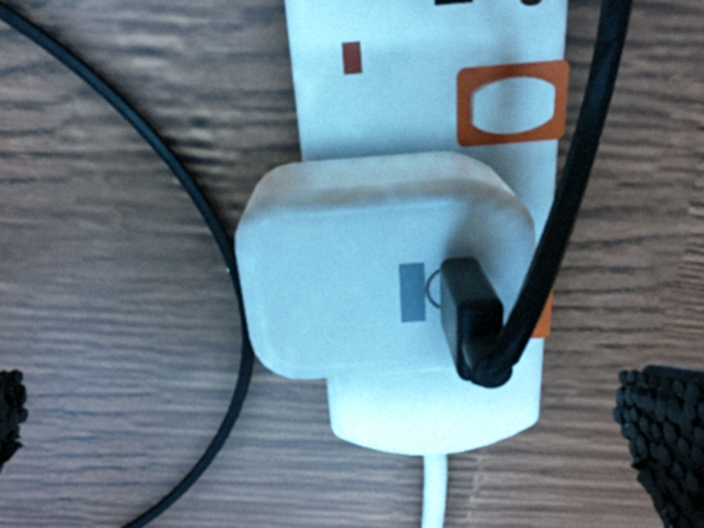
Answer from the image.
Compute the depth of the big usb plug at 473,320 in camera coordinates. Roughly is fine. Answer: 9 centimetres
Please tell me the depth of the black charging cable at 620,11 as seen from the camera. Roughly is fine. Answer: 8 centimetres
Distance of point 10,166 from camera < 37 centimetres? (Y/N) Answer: Y
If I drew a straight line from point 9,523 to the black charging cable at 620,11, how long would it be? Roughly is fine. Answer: 26 centimetres
